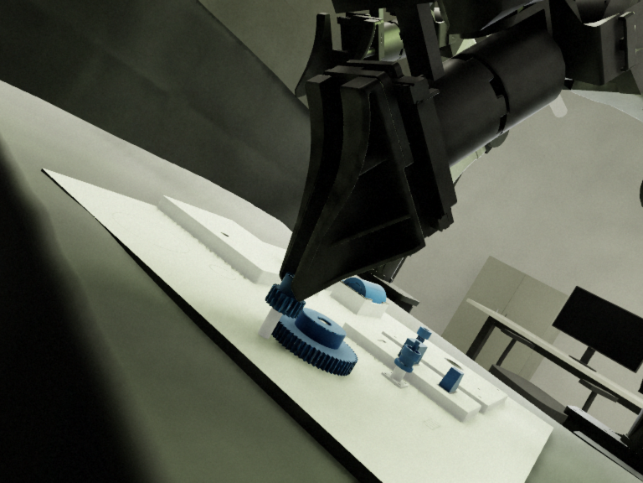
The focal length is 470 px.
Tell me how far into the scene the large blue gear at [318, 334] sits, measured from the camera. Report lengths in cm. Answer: 29.2 cm
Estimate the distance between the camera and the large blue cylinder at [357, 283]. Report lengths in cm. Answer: 50.5 cm
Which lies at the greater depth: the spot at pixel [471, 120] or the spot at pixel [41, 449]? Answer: the spot at pixel [471, 120]
